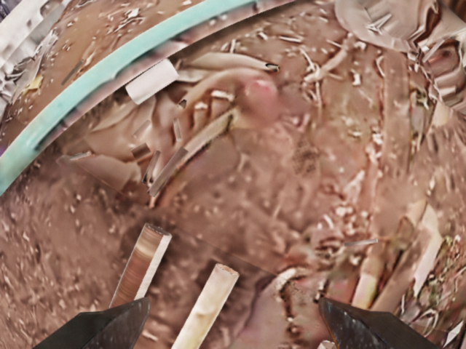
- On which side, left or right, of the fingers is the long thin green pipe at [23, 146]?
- Left.
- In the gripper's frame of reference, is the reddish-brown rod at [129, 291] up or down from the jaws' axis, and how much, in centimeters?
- Down by 2.5cm.
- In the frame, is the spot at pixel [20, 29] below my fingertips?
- No.
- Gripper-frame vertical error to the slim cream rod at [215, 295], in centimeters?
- Down by 2.2cm.
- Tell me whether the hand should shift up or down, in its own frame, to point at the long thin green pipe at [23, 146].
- Up.
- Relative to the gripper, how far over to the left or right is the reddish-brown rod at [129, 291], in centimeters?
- Left by 7.6cm.
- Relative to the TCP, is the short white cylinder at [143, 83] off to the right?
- No.
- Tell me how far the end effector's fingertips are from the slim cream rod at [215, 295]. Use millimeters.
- 61mm.
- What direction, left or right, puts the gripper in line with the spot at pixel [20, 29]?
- Left.
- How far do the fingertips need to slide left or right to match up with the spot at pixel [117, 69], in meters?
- Left by 0.095m.
